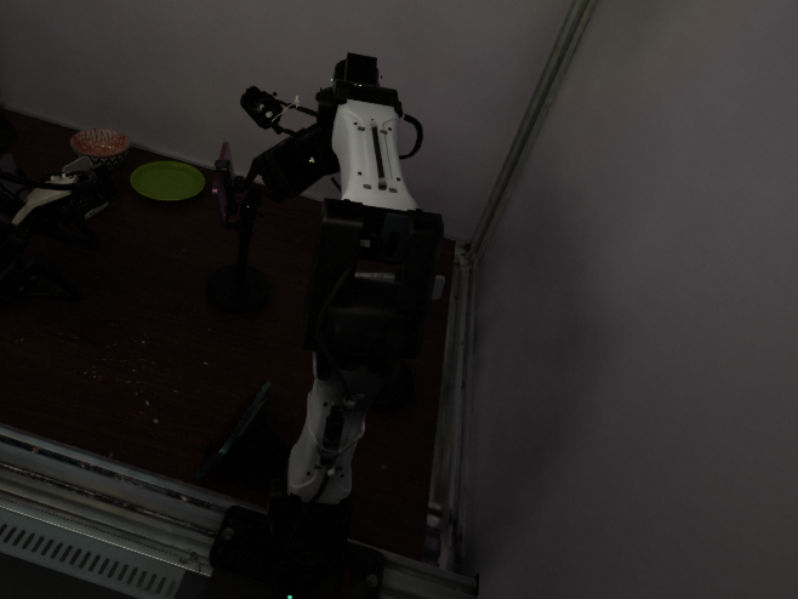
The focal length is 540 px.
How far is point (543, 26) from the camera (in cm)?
97.6
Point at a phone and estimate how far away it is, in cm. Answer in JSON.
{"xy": [227, 438], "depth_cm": 66.1}
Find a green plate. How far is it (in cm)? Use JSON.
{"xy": [149, 180], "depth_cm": 116.4}
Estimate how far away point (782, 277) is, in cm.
31.9
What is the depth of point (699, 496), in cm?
33.4
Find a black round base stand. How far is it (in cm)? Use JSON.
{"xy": [227, 286], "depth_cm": 94.6}
